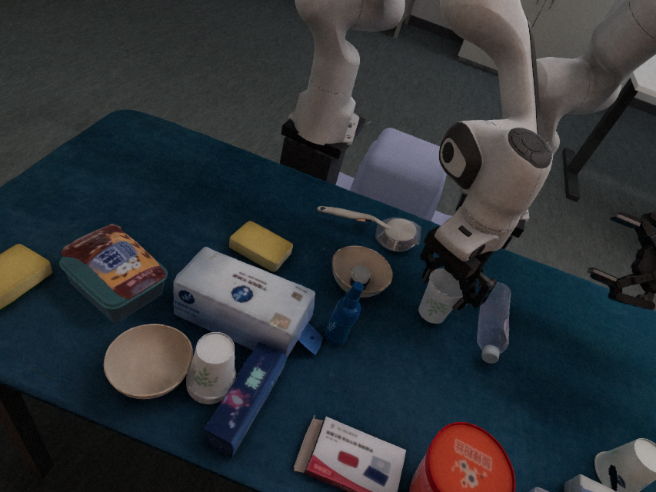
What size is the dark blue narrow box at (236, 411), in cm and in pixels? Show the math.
Physical size ≈ 16.6 cm
Edges: (214, 448), (274, 349)
Size in pixels = √((274 − 214)² + (448 − 349)²) = 116 px
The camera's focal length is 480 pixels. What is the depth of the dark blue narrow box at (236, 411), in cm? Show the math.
Depth = focal length × physical size / size in pixels = 480 × 16.6 / 116 = 68.7 cm
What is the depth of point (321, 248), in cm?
100.0
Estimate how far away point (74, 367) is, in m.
0.703
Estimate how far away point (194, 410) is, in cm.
70.1
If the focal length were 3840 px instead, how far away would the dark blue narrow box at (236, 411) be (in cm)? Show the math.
Depth = focal length × physical size / size in pixels = 3840 × 16.6 / 116 = 549.5 cm
